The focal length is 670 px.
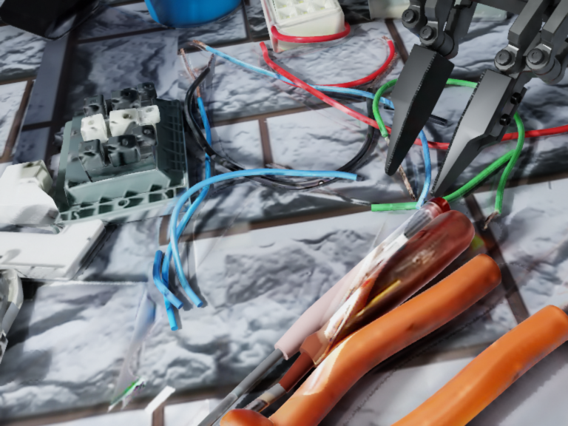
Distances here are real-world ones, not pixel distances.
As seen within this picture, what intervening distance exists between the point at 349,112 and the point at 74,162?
15.4 centimetres

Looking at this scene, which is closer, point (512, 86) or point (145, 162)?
point (512, 86)

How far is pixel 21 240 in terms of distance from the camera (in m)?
0.340

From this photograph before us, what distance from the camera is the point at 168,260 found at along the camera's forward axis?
322 millimetres

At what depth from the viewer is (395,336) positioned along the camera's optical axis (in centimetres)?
26.3

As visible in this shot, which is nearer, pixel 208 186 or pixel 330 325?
pixel 330 325

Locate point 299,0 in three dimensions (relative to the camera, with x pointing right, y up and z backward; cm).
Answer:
(1.1, 14.6, -46.0)

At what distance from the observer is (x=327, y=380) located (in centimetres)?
25.1

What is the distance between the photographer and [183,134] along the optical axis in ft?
1.292

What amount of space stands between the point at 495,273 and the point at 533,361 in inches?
1.63

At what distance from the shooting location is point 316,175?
0.349 meters

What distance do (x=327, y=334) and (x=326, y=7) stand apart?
258 millimetres

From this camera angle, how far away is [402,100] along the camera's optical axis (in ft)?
1.016

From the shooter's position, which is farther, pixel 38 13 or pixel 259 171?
pixel 38 13

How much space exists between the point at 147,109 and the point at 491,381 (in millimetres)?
230

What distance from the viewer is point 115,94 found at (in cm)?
37.7

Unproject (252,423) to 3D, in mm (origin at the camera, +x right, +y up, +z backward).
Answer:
(-11, -76, -241)
